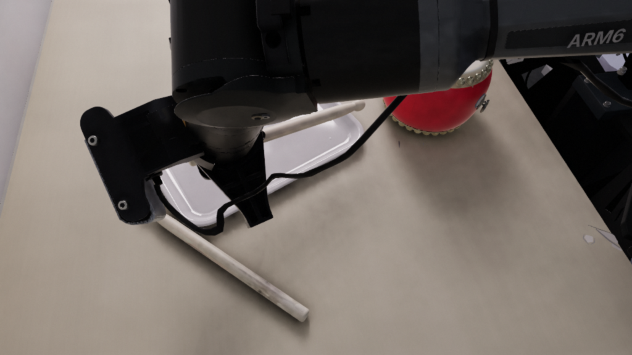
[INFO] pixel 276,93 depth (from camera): 6.9 inches
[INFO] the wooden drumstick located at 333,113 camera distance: 19.3 inches
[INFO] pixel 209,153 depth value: 11.9 inches
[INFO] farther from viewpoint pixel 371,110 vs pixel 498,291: pixel 371,110
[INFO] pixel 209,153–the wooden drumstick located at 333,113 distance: 8.6 inches
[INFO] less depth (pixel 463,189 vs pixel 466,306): pixel 466,306
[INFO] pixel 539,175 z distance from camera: 21.7 inches
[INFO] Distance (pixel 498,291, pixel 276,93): 15.3 inches
